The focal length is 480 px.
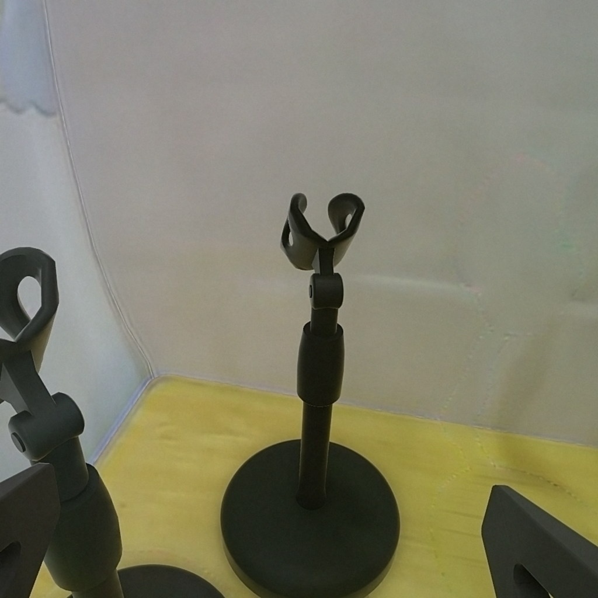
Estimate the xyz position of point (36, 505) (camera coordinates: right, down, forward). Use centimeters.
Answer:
(-5.1, 4.0, 9.5)

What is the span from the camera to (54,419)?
13.3cm

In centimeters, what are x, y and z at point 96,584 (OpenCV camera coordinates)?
(-6.7, 9.5, 16.0)

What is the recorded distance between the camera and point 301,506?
286mm

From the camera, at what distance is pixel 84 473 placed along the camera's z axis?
148 millimetres

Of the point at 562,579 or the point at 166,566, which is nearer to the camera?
the point at 562,579

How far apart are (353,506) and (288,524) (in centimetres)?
4.1

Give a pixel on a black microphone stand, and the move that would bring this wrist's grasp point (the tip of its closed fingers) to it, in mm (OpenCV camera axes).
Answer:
(331,500), offset (25, 79, 187)

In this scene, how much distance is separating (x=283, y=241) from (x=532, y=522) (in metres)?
0.183

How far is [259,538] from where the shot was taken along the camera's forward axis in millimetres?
270

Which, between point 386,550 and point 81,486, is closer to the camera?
point 81,486

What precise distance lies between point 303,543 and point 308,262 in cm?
15.6

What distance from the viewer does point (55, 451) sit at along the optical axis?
5.30 inches

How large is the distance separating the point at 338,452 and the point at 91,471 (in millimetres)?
201

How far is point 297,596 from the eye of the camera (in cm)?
25.1

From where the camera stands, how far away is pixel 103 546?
0.510 feet

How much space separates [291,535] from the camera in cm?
27.1

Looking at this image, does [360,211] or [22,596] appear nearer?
[22,596]
